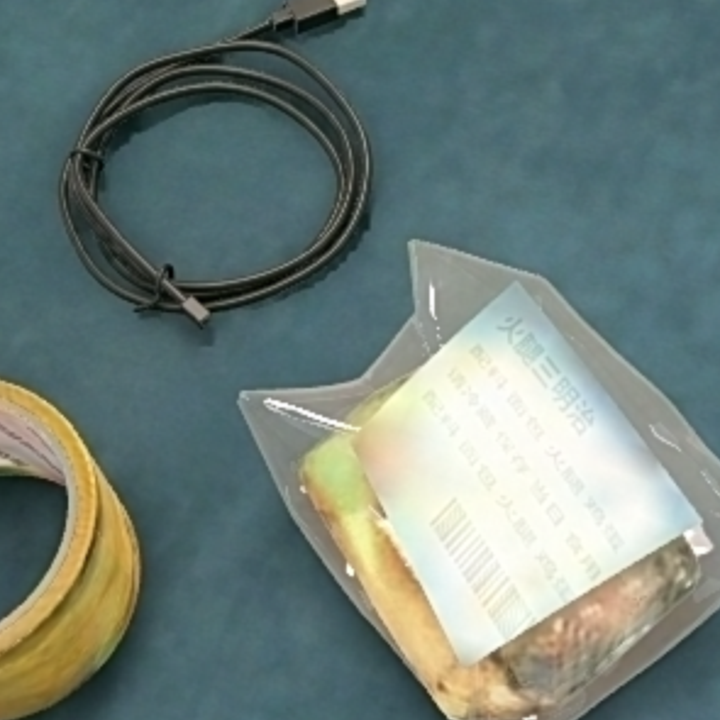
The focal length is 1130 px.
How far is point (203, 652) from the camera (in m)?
0.348
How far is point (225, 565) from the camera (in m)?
0.359
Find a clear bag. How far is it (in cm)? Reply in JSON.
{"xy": [577, 579], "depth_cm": 30.3}
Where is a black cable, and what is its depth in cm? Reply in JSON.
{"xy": [298, 13], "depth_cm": 44.0}
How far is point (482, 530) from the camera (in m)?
0.308
